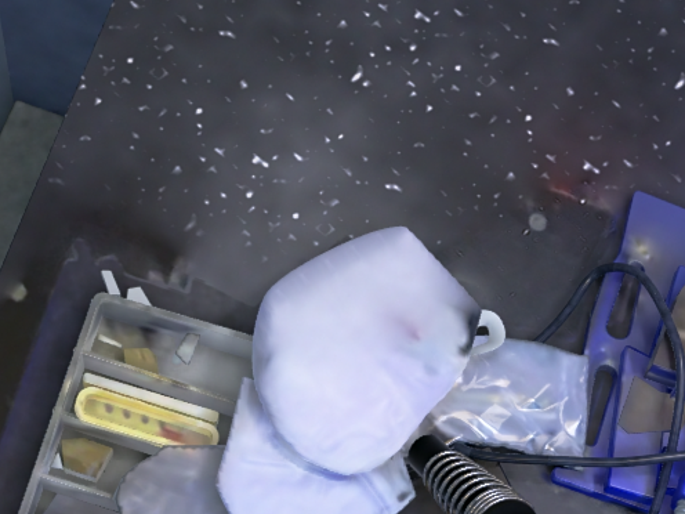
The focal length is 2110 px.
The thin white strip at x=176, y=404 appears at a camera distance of 1154 millimetres.
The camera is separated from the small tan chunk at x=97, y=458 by 1161 millimetres.
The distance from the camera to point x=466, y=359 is 1146 millimetres.
